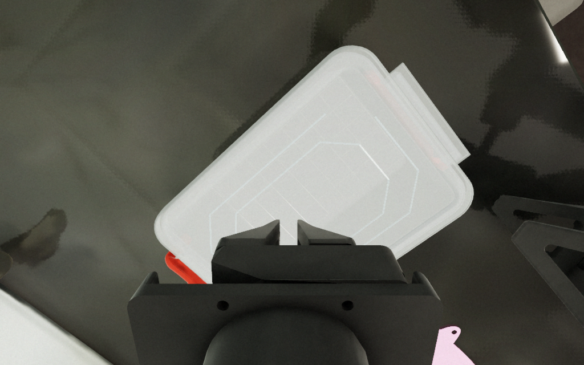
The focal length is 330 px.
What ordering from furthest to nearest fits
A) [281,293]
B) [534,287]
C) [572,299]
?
[534,287] → [572,299] → [281,293]

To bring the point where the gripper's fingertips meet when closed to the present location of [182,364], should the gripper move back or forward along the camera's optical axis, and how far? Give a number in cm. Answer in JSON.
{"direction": "back", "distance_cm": 9.6}

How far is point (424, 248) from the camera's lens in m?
0.350

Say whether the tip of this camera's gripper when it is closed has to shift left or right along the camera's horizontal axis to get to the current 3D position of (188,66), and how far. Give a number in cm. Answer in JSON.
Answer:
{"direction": "left", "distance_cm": 8.9}

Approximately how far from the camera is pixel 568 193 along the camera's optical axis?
0.324m

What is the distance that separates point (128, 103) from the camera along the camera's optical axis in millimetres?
301

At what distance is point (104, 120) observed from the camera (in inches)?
12.08

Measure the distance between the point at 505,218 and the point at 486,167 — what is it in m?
0.063

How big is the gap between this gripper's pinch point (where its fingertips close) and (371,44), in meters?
0.178

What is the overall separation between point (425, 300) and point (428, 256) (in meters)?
0.274

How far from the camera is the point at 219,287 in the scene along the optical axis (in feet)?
0.352

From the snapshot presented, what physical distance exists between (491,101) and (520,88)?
0.085 ft

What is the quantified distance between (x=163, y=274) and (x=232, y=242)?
10.91 inches

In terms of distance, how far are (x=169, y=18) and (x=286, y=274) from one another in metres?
0.253

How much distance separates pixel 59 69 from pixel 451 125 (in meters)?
0.358

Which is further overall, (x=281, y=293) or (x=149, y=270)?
(x=149, y=270)

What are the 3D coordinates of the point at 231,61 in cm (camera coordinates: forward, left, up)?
(28.6, 5.3, 10.6)

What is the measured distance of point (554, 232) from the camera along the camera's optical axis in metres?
0.182

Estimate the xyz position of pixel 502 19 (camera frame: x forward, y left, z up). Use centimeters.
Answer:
(27.1, -17.5, 13.5)

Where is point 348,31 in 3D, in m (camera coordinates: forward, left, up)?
(0.276, -0.047, 0.128)

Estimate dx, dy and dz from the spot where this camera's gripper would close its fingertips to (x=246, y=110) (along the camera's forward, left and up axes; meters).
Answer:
(0.091, 0.040, 0.096)

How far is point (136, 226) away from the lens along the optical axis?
346 mm

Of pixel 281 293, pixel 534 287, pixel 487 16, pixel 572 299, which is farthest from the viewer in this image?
pixel 534 287

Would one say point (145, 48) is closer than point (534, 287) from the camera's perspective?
Yes

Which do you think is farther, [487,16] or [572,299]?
[487,16]

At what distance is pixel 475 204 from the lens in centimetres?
33.0

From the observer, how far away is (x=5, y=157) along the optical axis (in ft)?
1.055
